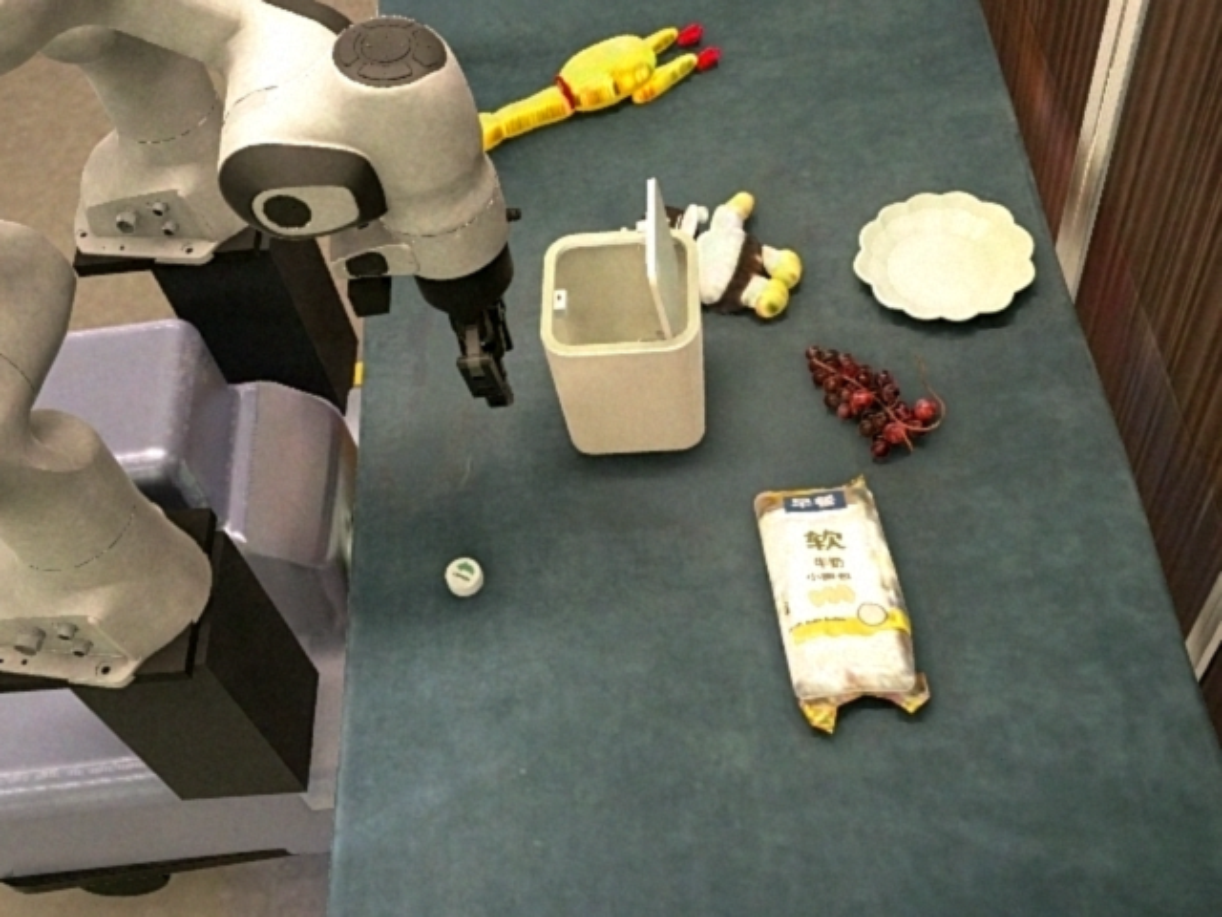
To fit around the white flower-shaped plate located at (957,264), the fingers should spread 0.17 m.
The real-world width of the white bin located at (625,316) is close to 0.14 m.
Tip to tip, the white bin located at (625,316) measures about 0.21 m.
